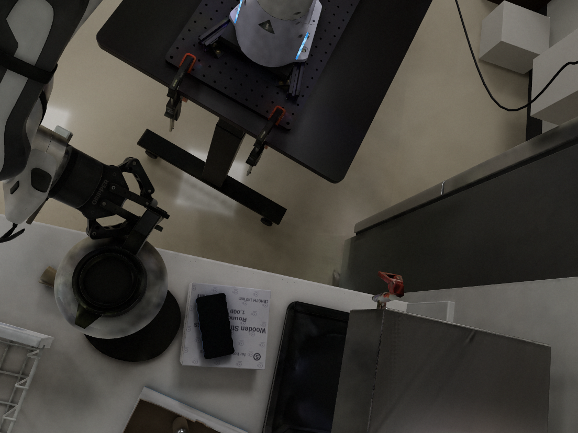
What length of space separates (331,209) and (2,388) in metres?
1.368

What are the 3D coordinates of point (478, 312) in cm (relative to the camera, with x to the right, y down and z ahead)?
(32.0, 16.3, 78.7)

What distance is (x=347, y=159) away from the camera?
3.394 ft

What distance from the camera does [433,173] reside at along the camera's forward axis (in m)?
2.102

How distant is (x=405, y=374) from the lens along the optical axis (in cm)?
50.2

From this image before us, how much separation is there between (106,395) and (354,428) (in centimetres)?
50.3

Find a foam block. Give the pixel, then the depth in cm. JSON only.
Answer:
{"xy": [210, 323], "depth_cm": 80.3}

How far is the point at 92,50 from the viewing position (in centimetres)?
181.3

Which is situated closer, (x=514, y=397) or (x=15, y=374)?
(x=514, y=397)

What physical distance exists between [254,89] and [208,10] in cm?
20.4

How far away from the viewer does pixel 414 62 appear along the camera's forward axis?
220.1 cm

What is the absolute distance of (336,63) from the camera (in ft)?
3.540

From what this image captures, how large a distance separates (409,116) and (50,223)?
61.29 inches

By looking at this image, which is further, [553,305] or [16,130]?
[553,305]

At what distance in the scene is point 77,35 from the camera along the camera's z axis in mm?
1810

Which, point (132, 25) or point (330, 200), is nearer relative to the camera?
point (132, 25)

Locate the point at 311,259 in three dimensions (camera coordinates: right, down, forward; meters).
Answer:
(0.092, 0.171, 1.872)

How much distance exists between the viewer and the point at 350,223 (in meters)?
1.947
